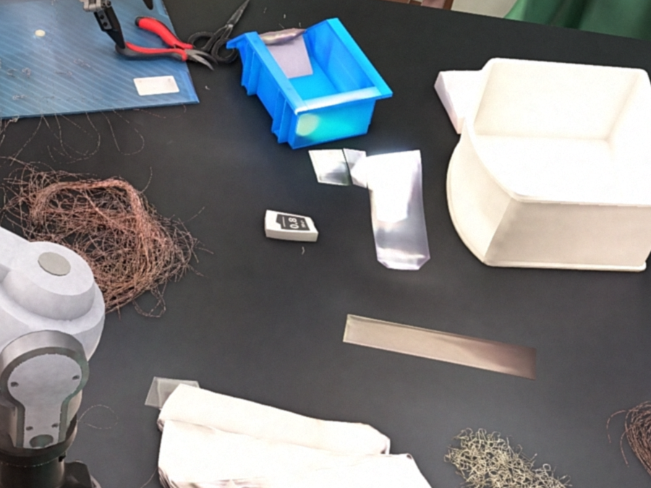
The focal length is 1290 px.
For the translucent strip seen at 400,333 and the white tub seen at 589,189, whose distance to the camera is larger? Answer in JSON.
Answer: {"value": "white tub"}
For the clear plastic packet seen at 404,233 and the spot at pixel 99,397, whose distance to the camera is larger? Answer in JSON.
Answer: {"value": "clear plastic packet seen at 404,233"}
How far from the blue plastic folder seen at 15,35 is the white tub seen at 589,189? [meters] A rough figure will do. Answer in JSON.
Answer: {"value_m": 0.7}
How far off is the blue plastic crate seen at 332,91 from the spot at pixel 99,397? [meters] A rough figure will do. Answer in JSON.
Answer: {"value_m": 0.6}
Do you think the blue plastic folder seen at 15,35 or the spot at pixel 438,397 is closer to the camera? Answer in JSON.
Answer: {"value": "spot at pixel 438,397"}
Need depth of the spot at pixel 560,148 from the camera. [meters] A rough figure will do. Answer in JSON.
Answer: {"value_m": 1.6}
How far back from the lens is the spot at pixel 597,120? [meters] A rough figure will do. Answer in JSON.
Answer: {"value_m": 1.6}
